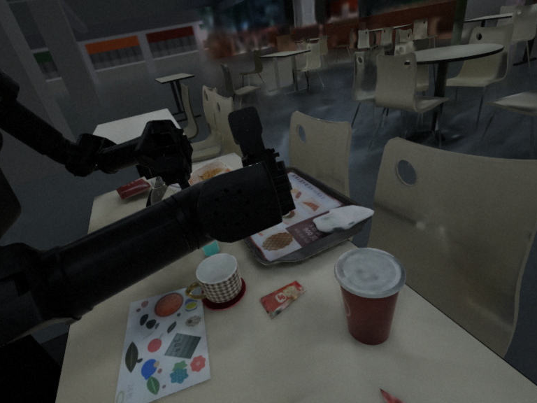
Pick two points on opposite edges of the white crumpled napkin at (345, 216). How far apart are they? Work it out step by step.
True size ≈ 13.1 cm
Edge pixels: (316, 225), (371, 209)
Size in the image = √((371 − 316)² + (225 − 209)²) = 57 px
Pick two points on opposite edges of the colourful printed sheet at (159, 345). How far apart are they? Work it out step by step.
True size ≈ 15.0 cm
Edge pixels: (123, 350), (206, 340)
Size in the image = √((206 − 123)² + (350 − 340)²) = 84 px
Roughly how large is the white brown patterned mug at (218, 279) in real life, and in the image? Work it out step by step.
True size ≈ 9.1 cm
Edge pixels: (208, 299), (231, 254)
Size in the image = √((231 − 208)² + (299 − 254)²) = 51 px
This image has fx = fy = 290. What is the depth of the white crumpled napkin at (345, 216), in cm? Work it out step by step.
Depth = focal length × true size / size in the image = 290 × 13.1 / 57 = 66.6 cm
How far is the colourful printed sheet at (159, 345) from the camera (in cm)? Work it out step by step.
Depth = focal length × true size / size in the image = 290 × 15.0 / 84 = 51.8 cm
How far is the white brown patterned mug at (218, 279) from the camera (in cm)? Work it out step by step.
Depth = focal length × true size / size in the image = 290 × 9.1 / 51 = 51.7 cm
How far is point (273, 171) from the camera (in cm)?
39.5
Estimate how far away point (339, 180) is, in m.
1.038
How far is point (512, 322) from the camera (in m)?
0.680
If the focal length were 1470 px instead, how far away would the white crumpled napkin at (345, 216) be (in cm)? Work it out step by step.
Depth = focal length × true size / size in the image = 1470 × 13.1 / 57 = 337.8 cm
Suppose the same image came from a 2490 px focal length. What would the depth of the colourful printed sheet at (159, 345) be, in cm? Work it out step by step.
Depth = focal length × true size / size in the image = 2490 × 15.0 / 84 = 444.6 cm
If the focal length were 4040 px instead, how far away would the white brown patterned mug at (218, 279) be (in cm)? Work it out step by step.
Depth = focal length × true size / size in the image = 4040 × 9.1 / 51 = 720.9 cm
